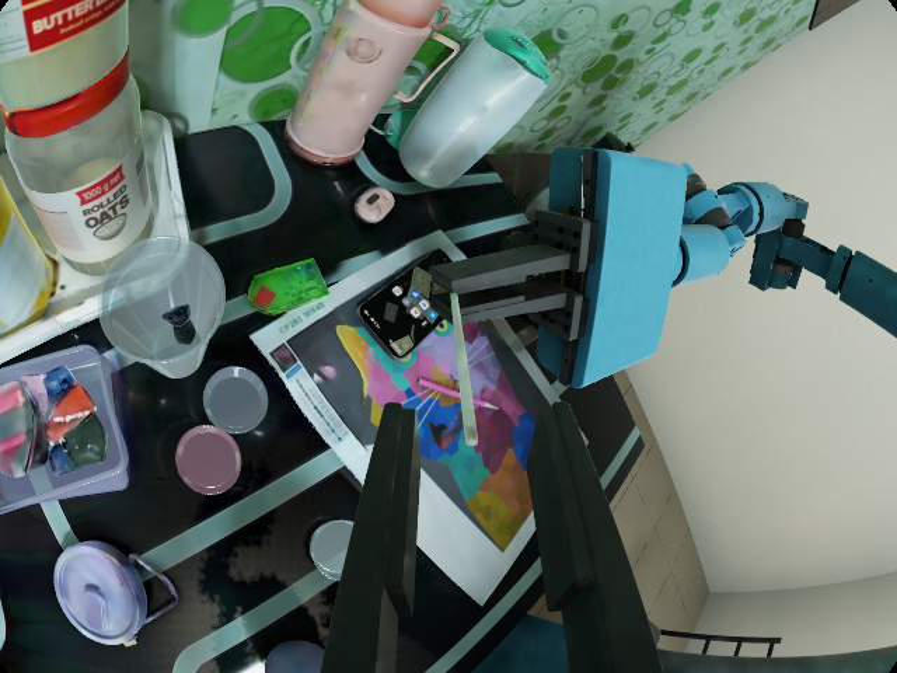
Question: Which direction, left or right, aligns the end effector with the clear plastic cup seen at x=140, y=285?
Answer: For the clear plastic cup seen at x=140, y=285, it's left.

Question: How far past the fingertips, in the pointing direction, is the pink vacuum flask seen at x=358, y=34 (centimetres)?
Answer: 35.7 centimetres.

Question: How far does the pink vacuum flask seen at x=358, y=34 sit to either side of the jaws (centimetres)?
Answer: 9.8 centimetres to the left.

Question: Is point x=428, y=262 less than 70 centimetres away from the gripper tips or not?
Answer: Yes.

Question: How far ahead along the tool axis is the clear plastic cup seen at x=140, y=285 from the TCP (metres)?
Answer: 0.150 metres in the pointing direction.

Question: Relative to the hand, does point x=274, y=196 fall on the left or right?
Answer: Pretty sure it's left.

